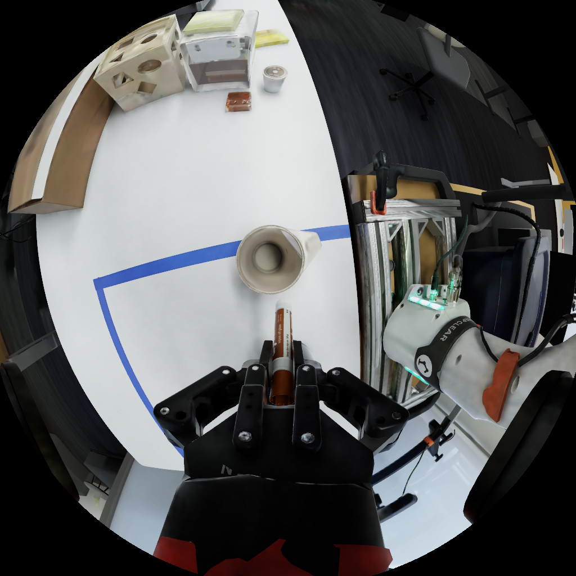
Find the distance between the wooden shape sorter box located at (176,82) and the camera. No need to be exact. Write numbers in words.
twenty-one centimetres

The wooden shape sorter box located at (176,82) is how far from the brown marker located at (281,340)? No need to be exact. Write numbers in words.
forty-eight centimetres

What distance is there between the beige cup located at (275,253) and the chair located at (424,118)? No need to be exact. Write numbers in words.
one hundred eighty-one centimetres

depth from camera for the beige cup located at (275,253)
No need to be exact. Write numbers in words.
thirty-four centimetres

